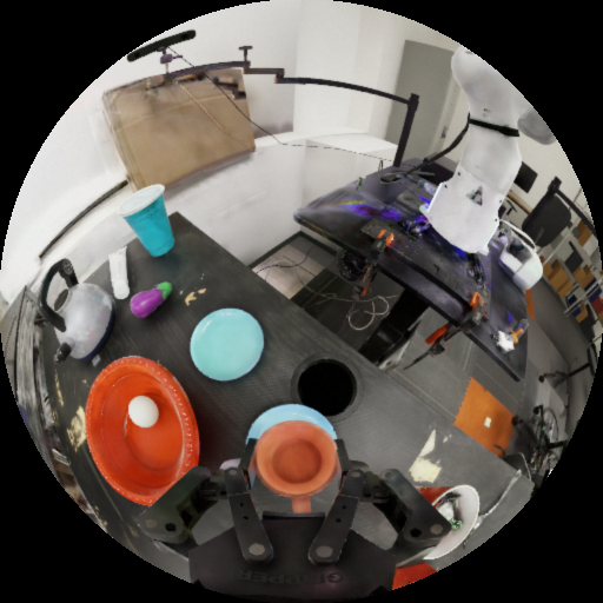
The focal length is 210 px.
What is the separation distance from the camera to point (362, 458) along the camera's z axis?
18.6 cm

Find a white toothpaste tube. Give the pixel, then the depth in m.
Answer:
(120, 263), 0.299 m

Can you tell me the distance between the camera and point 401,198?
0.469 m

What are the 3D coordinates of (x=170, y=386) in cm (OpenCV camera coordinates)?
(-13.3, 8.7, 17.0)

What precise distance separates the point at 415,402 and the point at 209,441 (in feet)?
0.856

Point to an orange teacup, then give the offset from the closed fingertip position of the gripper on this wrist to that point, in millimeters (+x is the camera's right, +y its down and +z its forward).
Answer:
(309, 461), offset (11, 20, 4)

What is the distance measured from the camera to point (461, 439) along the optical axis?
0.187 meters

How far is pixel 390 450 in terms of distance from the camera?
0.190m

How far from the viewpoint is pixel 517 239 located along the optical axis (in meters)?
0.368

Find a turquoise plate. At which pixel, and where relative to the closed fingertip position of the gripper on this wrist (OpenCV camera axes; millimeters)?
(224, 340), offset (-97, -63, 121)

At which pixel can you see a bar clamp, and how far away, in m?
(444, 340), 0.306 m

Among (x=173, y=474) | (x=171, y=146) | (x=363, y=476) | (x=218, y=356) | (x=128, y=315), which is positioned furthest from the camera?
(x=171, y=146)

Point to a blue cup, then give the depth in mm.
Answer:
(136, 212), 242 mm

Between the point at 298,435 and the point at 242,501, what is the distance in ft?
0.296

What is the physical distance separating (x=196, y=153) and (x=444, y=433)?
0.962 metres

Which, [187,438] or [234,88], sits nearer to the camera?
[187,438]

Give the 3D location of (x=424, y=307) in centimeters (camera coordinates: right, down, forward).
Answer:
(28.5, 1.5, 42.6)

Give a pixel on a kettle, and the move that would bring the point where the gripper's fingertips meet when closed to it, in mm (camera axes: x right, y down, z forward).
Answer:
[85, 311], offset (-322, -99, 57)

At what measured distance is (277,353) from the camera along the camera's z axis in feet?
0.841

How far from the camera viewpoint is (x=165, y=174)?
499 millimetres

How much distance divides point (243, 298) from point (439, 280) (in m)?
0.332

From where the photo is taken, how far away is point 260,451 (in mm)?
122

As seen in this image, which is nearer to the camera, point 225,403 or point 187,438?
point 187,438
